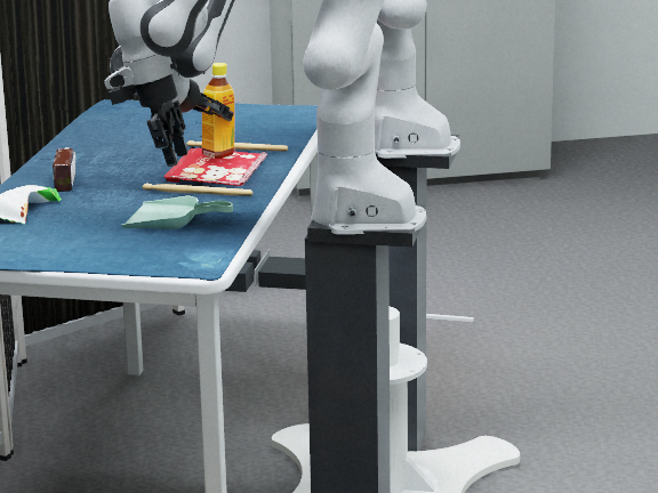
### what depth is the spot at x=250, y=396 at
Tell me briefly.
I'd estimate 4.28 meters.

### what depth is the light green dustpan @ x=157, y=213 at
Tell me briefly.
I'd estimate 3.40 meters.

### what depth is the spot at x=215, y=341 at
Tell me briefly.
I'd estimate 3.13 meters.

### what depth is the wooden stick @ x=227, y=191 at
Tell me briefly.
I'd estimate 3.50 meters.

